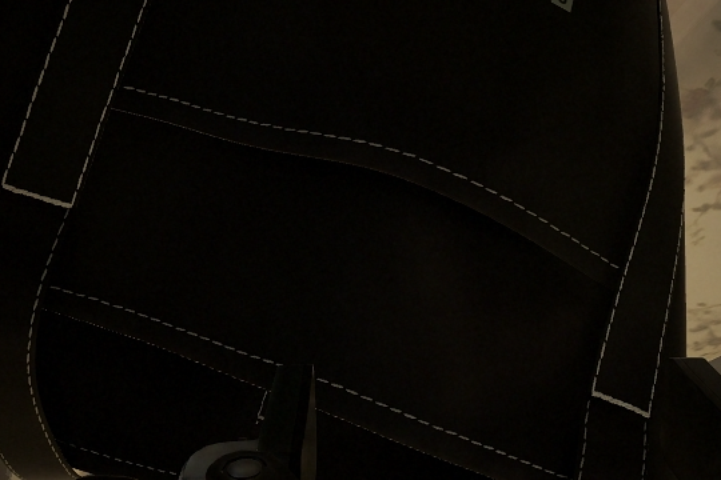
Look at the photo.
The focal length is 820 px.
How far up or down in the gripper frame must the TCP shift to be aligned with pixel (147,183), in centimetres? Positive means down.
-1.6
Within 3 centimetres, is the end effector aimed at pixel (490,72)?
no
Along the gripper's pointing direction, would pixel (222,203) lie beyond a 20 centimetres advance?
no
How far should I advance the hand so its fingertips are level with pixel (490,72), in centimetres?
15.2
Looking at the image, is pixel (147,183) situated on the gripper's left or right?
left
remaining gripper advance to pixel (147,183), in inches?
5.7
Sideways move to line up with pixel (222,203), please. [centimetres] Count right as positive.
-7.6
